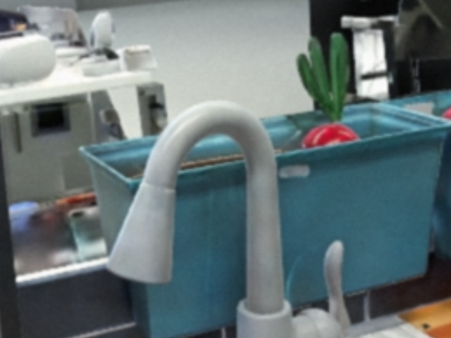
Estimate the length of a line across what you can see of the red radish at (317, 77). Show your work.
True size ~ 3.9 cm
Edge pixels: (299, 77), (348, 77)
Size in pixels = 348 - 299 = 49 px
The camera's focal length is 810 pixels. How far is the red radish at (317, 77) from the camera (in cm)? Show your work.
Distance from the camera = focal length * true size / size in pixels = 810 * 3.9 / 49 = 64.5 cm
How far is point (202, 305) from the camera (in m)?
0.56
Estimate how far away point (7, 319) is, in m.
0.46
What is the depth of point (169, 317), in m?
0.55
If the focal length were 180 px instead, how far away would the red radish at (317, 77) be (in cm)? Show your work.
Distance from the camera = focal length * true size / size in pixels = 180 * 3.9 / 49 = 14.3 cm
